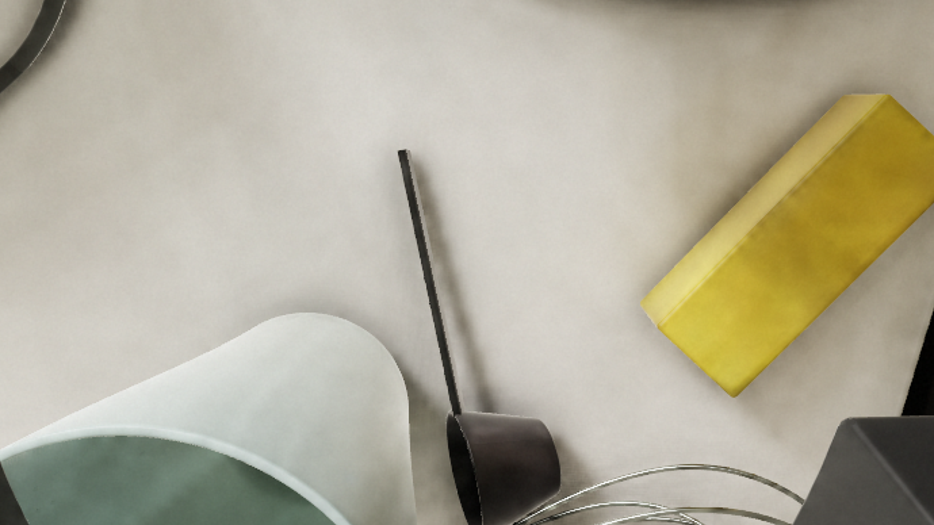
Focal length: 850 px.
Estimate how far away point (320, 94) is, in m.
0.245
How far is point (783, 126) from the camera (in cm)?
23.8
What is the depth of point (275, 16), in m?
0.244
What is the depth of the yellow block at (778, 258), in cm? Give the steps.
True span ≈ 8.1 cm
Edges: (685, 353), (917, 120)
Span in pixels = √((917 − 685)² + (353 − 120)²) = 329 px
Distance = focal length × true span ÷ span in pixels = 850 × 8.1 ÷ 329 = 20.9 cm
